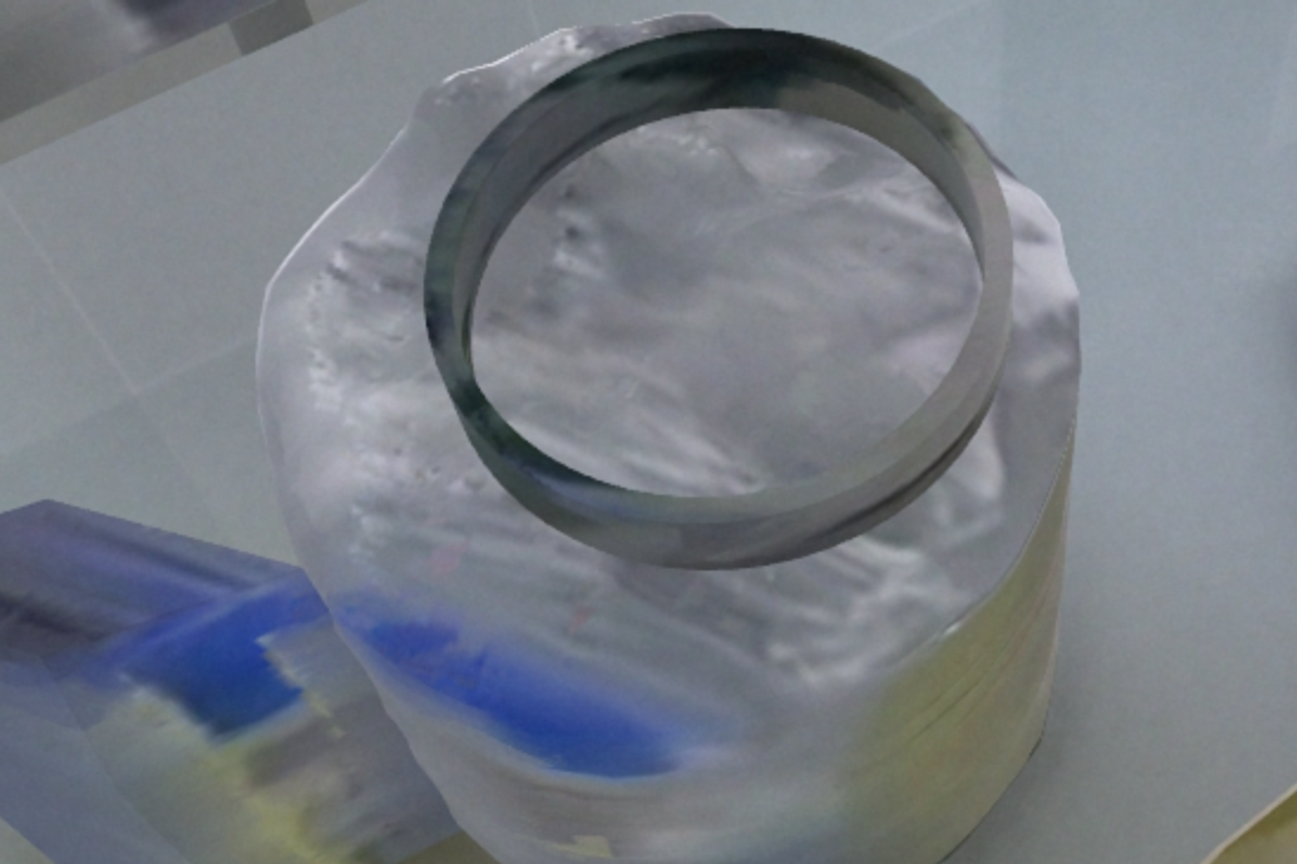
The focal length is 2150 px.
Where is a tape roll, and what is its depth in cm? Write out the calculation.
Location: (552, 491)
Edges: (424, 299), (1012, 299)
Apparent span = 1012 - 424 = 588 px
Physical span ~ 8.4 cm
Distance = focal length * physical span / apparent span = 2150 * 8.4 / 588 = 30.7 cm
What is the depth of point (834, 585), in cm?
30.2
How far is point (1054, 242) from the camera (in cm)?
33.3
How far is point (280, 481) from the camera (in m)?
0.332
